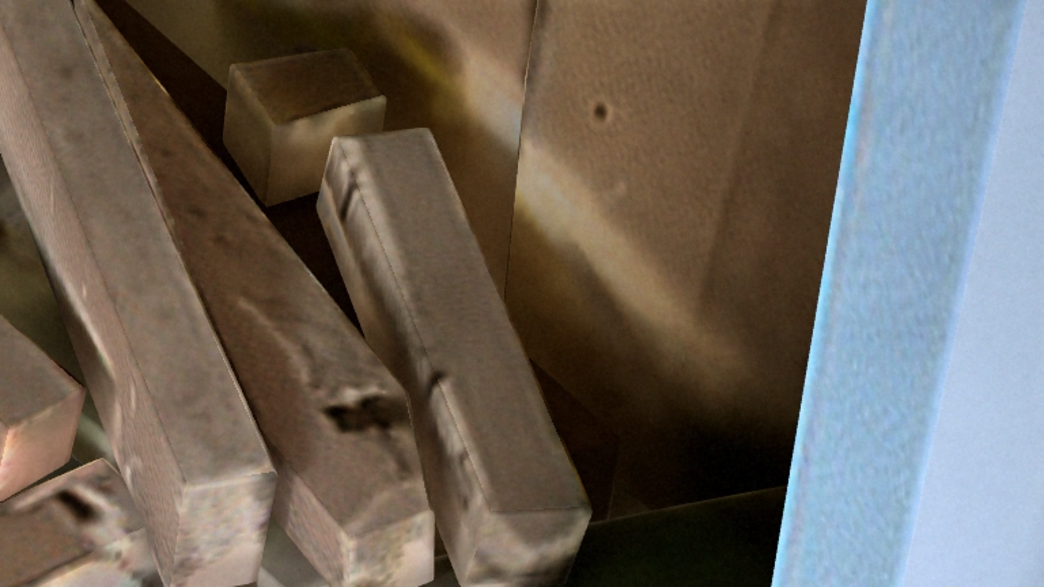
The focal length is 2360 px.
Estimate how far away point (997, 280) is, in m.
0.199
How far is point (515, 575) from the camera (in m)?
0.409
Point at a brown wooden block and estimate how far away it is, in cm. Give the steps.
Position in the image: (316, 87)
Opposite edges: (223, 138), (384, 116)
Size in pixels = √((384 - 223)² + (138 - 116)²) = 162 px
Real size ≈ 3.7 cm
Distance = focal length · real size / size in pixels = 2360 · 3.7 / 162 = 53.9 cm
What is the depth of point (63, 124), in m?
0.461
